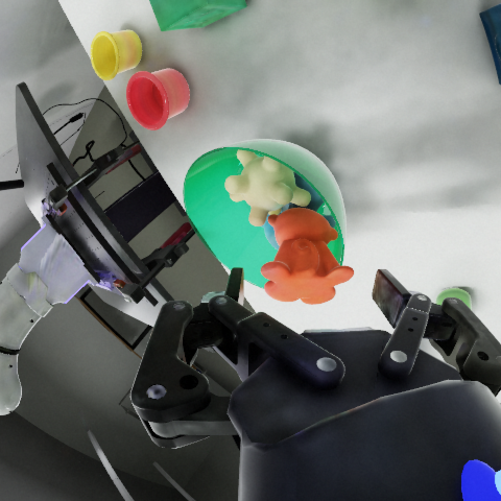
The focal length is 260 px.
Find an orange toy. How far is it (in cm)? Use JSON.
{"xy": [305, 229], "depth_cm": 19.9}
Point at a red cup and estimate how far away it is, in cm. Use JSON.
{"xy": [167, 90], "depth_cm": 21.2}
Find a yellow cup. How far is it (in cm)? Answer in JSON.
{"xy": [105, 62], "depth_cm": 22.7}
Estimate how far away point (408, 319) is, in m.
0.088
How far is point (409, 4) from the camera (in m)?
0.095
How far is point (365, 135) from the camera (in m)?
0.187
